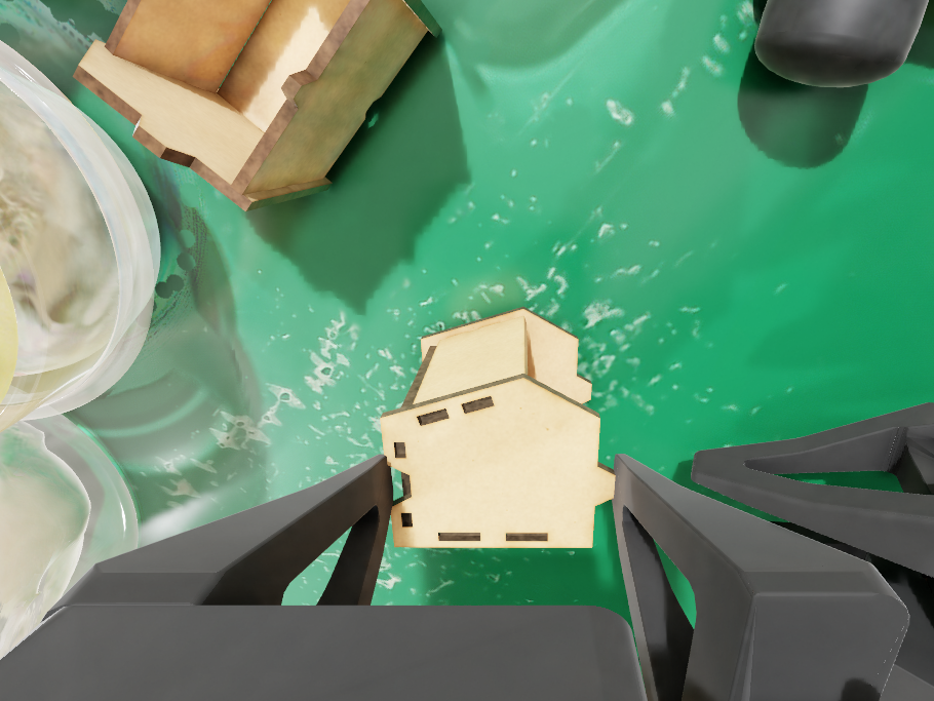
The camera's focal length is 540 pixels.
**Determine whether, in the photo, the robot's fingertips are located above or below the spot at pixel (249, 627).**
above

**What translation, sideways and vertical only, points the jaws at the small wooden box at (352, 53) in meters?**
left by 0.03 meters, up by 0.10 meters

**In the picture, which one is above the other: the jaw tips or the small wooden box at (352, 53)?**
the small wooden box at (352, 53)

